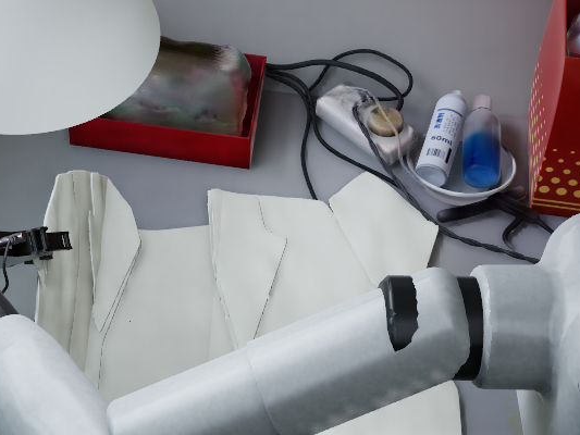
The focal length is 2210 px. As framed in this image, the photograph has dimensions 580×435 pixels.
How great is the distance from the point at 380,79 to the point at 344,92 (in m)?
0.047

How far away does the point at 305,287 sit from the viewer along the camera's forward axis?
8.028 feet

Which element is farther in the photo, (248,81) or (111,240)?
(248,81)

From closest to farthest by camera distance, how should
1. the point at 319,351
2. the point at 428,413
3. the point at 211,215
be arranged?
the point at 319,351, the point at 428,413, the point at 211,215

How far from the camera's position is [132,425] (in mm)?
1759

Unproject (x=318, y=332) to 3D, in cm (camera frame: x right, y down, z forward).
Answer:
(2.2, 9.1, 174.8)

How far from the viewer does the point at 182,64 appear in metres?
2.573

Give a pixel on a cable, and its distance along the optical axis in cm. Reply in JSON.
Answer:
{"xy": [398, 145], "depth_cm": 256.4}

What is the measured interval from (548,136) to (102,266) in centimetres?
51.8

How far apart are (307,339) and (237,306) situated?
0.672 meters

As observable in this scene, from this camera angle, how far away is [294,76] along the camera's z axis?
8.701 ft

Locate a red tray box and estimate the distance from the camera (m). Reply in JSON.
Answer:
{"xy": [192, 149], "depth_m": 2.553}

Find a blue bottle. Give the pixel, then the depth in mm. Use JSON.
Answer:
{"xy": [485, 150], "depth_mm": 2554}

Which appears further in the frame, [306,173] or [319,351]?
[306,173]

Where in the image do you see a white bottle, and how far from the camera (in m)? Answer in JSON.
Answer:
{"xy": [429, 162], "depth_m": 2.545}

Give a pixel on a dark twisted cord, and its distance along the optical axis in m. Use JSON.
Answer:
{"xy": [517, 255], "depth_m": 2.511}

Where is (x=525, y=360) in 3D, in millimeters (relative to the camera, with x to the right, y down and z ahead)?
(185, 112, 1735)

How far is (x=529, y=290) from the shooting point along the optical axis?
1740 mm

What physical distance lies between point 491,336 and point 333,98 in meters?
0.927

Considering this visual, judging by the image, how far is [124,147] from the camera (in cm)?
256.2

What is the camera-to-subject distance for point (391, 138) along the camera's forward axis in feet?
8.470

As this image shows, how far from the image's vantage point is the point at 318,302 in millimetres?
2433
